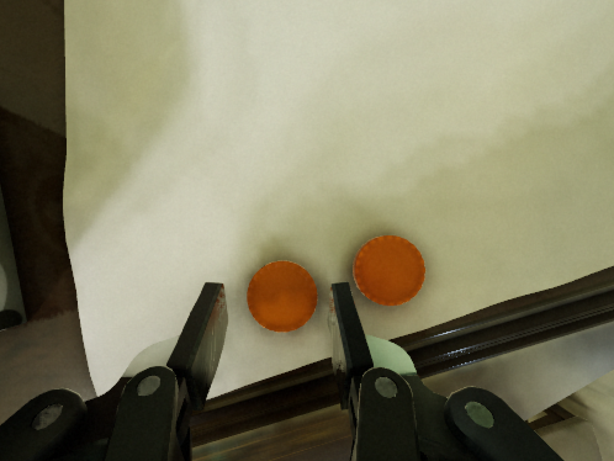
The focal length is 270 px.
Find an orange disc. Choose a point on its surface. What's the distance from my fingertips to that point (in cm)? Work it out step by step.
Where the fingertips would meet: pixel (277, 299), depth: about 11.0 cm
Orange disc: pixel (279, 308), depth: about 12.1 cm
Forward = object depth - fingertip depth = 12.1 - 11.0 = 1.1 cm
Right of the fingertips: about 0.0 cm
Down from the fingertips: about 0.7 cm
Total distance = sqrt(forward^2 + right^2 + down^2) = sqrt(1.1^2 + 0.0^2 + 0.7^2) = 1.3 cm
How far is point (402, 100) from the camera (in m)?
0.13
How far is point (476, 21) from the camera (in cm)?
13.3
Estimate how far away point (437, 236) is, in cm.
12.9
